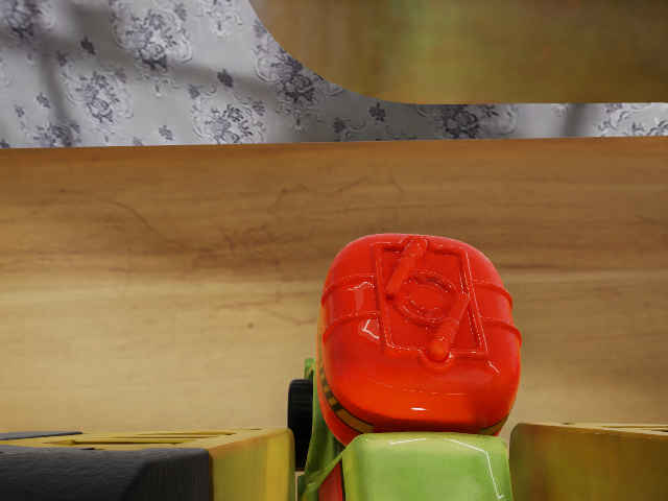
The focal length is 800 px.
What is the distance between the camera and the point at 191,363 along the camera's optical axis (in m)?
0.165

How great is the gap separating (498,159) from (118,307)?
106 millimetres

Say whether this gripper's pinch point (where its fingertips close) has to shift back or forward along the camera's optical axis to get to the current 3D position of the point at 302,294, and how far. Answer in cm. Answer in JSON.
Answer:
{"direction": "forward", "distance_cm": 6.7}

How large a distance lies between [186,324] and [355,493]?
91mm

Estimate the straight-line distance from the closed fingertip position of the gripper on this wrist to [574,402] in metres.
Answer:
0.062

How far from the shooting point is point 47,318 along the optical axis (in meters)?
0.173

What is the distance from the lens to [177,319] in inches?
6.83

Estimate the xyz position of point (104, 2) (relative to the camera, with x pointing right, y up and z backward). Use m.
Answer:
(-0.164, 0.177, -0.569)

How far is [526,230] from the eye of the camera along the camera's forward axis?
0.195 m

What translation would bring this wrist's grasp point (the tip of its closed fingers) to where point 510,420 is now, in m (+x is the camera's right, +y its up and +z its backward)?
(0.026, -0.002, -0.045)

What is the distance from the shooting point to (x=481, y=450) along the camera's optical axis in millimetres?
92

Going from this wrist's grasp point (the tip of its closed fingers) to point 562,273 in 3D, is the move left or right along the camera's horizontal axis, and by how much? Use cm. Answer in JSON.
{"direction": "right", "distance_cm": 4.4}

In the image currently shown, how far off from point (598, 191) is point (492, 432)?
124mm

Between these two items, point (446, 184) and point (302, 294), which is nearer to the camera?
point (302, 294)

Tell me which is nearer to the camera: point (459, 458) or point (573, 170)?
point (459, 458)

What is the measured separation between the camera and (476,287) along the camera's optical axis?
103 mm

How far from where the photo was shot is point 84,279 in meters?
0.182

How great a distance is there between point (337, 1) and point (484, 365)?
76 millimetres

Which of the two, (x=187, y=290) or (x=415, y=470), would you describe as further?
(x=187, y=290)

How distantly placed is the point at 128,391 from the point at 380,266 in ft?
0.260

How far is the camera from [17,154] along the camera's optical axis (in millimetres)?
212

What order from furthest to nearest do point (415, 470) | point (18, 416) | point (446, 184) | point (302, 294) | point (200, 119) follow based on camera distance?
1. point (200, 119)
2. point (446, 184)
3. point (302, 294)
4. point (18, 416)
5. point (415, 470)

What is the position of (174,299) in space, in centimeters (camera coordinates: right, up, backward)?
(-3.6, -1.1, -17.8)

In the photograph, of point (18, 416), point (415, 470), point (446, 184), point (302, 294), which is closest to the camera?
point (415, 470)

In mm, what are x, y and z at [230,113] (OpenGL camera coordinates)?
(-78, 103, -598)

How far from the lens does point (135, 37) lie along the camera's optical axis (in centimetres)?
58.1

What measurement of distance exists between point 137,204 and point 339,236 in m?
0.052
